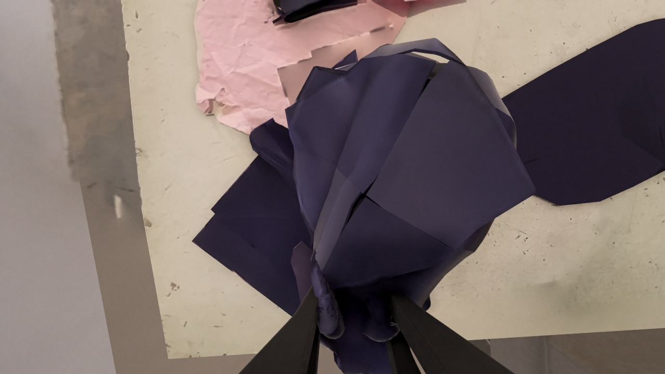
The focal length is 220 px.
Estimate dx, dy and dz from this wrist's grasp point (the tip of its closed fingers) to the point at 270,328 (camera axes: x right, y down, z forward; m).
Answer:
(-0.063, 0.068, 0.069)

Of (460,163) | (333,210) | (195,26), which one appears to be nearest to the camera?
(460,163)

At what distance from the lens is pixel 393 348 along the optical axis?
0.092m

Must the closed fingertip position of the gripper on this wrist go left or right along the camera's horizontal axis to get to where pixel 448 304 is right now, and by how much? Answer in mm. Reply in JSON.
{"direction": "right", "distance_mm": 89}

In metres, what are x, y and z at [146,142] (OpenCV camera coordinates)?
(-0.157, -0.037, 0.181)

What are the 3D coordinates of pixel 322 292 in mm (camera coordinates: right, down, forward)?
(-4, 47, 95)

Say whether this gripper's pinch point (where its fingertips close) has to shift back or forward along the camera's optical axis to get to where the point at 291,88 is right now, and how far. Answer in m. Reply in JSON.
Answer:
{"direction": "forward", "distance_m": 0.060}

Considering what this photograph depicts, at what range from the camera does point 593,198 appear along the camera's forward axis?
178mm

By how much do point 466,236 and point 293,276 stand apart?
14.8cm

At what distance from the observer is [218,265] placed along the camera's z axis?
0.603 feet

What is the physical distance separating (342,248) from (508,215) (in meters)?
0.169

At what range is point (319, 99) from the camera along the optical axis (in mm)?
107

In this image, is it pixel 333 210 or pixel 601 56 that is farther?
pixel 601 56

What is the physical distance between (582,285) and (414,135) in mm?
235

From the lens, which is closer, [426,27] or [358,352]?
[358,352]

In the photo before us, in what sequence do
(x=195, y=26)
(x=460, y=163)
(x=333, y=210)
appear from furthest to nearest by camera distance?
(x=195, y=26)
(x=333, y=210)
(x=460, y=163)

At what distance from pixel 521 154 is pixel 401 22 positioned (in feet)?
0.479

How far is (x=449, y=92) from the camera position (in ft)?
0.246

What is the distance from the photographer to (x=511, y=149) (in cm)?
7.2

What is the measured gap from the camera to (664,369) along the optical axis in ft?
0.737

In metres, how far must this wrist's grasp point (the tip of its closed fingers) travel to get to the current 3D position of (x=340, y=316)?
0.021

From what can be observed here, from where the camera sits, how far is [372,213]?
0.261 ft

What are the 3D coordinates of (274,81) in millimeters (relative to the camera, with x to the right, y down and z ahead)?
(-48, -86, 177)

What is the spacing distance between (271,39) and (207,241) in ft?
0.577

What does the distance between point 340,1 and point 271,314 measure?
10.46 inches

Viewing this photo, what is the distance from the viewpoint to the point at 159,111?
18.0 centimetres

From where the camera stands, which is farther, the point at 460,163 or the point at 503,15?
the point at 503,15
